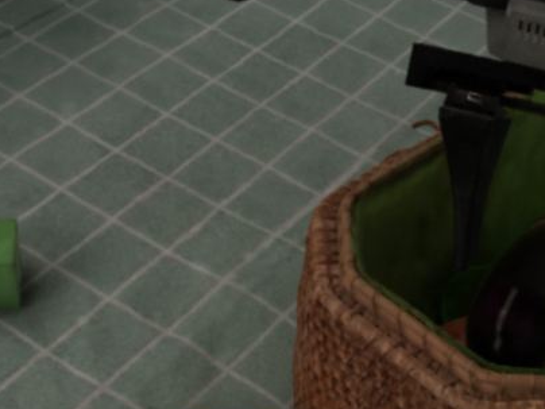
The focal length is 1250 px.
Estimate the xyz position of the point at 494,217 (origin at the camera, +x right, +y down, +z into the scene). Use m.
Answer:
(0.117, 0.007, 0.653)

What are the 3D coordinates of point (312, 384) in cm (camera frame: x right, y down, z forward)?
(1.8, 8.0, 56.1)

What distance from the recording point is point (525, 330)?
1.703 ft

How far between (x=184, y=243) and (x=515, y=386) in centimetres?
27.0

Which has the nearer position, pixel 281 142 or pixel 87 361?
pixel 87 361

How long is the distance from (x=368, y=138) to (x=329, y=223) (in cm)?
23.9

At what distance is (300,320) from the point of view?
58.3 centimetres

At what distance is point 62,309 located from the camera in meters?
0.664

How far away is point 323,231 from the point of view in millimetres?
551

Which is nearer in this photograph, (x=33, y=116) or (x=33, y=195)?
(x=33, y=195)

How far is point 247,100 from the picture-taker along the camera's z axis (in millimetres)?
808

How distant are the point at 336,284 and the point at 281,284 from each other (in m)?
0.158

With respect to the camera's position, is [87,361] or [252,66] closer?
[87,361]

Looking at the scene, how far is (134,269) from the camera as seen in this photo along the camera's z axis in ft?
2.261

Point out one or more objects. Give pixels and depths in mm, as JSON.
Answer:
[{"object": "purple eggplant", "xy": [542, 262], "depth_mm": 553}]

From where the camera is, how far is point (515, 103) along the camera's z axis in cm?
52.6

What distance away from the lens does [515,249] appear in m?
0.569

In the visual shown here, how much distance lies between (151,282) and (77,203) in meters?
0.076
